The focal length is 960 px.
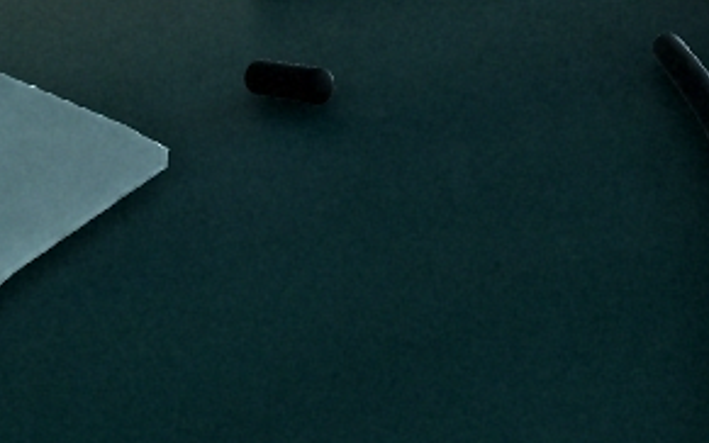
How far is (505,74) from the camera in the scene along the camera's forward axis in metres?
0.253

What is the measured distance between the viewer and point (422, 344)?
163mm

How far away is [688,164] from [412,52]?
0.356ft

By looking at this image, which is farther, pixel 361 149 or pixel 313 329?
pixel 361 149

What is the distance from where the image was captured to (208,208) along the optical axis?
22.2cm

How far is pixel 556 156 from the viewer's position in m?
0.208

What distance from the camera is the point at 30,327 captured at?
19.5 cm

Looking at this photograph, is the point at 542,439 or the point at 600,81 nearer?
the point at 542,439

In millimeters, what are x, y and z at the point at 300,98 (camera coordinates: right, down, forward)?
(-14, -33, 257)

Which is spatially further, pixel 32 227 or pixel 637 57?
pixel 637 57

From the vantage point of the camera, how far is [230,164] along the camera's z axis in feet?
0.785

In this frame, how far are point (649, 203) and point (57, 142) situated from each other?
0.490ft

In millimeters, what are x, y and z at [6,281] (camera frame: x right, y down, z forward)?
(-69, 11, 213)

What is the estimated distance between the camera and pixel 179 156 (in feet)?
0.817

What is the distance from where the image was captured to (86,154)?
0.804 feet

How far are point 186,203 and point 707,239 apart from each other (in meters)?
0.117

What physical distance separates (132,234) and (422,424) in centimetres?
9.6
